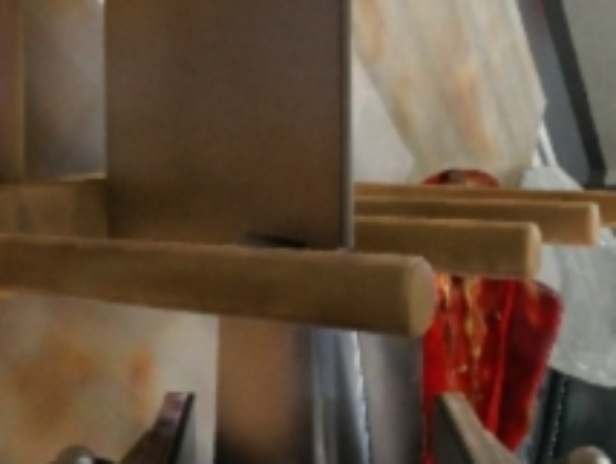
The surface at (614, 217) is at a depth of 206 millimetres.
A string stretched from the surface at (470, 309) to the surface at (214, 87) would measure 242 millimetres.
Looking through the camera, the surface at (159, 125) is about 148 millimetres away.
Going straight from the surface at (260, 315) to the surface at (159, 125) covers 58 millimetres.
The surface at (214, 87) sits 130 millimetres from the camera.
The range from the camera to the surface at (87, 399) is 197 millimetres.
